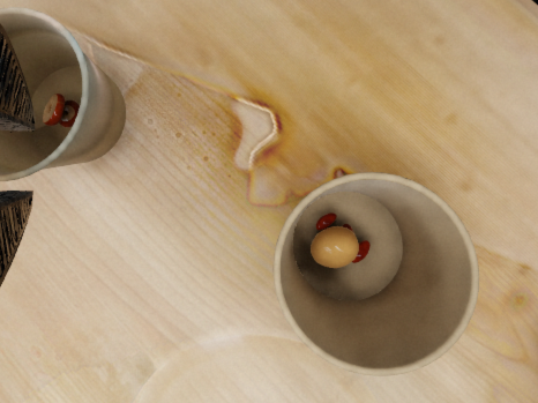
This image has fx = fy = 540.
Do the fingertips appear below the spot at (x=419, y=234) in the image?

no

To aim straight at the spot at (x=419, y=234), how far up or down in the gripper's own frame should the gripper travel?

down: 3.2 cm

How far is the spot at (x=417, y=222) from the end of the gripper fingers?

16.5 cm

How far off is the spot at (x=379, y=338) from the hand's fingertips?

15.5 cm

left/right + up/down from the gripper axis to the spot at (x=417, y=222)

right: 15.3 cm; down: 2.6 cm

